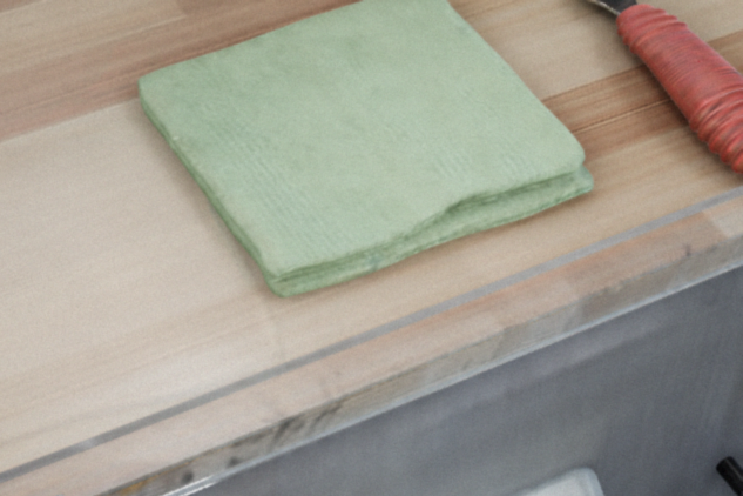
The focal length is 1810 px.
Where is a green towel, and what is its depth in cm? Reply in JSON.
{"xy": [404, 94], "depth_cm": 55.5}
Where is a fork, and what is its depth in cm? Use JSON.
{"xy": [709, 73], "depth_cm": 55.2}
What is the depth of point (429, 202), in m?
0.525
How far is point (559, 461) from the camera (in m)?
0.610
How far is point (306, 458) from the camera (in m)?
0.537
